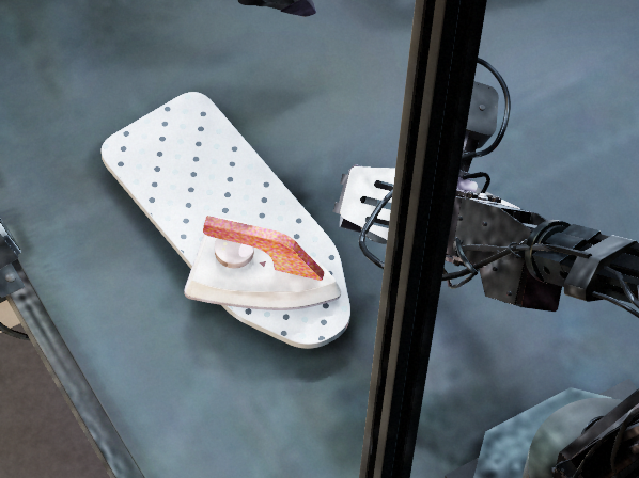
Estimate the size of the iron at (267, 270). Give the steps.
True size: about 12.4 cm
Opposite edges: (195, 256), (337, 284)
Size in pixels = sqrt((337 - 195)^2 + (284 - 256)^2) = 145 px
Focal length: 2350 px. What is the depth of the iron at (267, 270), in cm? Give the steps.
Depth = focal length * true size / size in pixels = 2350 * 12.4 / 145 = 201.0 cm
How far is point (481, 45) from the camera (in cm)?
219.3
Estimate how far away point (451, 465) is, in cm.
196.9
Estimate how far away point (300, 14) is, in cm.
202.5
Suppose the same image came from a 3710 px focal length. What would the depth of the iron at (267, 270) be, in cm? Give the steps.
Depth = focal length * true size / size in pixels = 3710 * 12.4 / 145 = 317.3 cm
